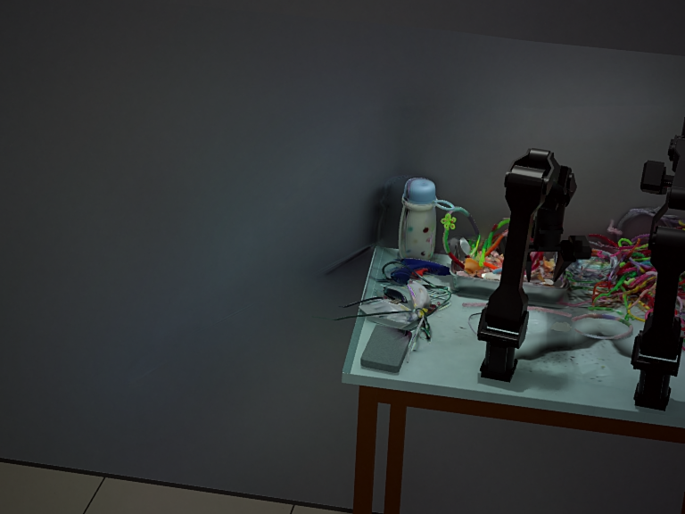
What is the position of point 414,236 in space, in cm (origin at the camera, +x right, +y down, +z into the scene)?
(15.9, -4.4, 349.3)

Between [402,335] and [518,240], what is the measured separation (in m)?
0.33

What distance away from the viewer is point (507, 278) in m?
3.04

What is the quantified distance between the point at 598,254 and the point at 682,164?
0.55 metres

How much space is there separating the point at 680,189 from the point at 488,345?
49.8 centimetres

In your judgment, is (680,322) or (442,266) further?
(442,266)

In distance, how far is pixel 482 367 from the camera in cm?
308.3

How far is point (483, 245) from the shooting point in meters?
3.47

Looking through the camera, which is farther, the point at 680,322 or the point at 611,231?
the point at 611,231

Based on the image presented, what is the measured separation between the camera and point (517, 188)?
9.844 ft

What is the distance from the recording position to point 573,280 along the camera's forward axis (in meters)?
3.40

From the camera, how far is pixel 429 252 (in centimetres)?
352.1

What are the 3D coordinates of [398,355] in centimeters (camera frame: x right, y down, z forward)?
(11.0, 19.4, 311.7)

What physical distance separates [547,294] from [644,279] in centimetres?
21.2

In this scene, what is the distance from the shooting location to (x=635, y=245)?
133.66 inches

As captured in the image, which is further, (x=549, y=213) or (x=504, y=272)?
(x=549, y=213)

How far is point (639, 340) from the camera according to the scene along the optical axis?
9.804ft
